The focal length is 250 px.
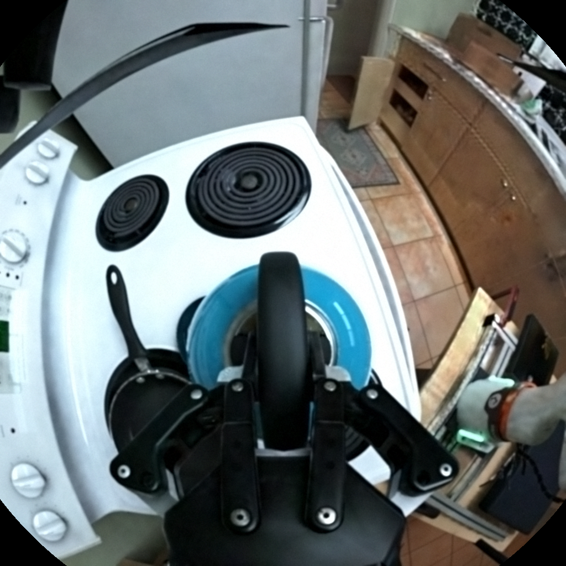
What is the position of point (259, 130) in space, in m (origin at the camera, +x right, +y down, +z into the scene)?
(-0.054, -0.347, 0.484)

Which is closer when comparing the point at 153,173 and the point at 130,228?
the point at 130,228

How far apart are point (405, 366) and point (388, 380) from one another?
0.034 meters

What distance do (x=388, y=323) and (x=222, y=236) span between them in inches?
11.97

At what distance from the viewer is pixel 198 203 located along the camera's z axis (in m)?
0.434

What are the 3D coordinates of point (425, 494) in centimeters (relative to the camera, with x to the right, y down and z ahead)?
(5.3, 7.9, 5.6)

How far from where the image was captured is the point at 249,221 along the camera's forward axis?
1.317 ft

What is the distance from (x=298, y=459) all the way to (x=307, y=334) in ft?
0.212

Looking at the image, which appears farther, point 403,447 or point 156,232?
point 156,232

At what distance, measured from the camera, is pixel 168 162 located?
46.3cm

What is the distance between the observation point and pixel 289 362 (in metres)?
0.118

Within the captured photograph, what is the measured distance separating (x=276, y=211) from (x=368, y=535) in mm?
437

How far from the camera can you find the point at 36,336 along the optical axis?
22.5 cm

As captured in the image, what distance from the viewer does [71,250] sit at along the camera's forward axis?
0.391 m

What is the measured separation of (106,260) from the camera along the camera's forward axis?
39.6 cm

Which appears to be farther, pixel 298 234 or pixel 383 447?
pixel 298 234

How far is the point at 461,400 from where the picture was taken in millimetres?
416
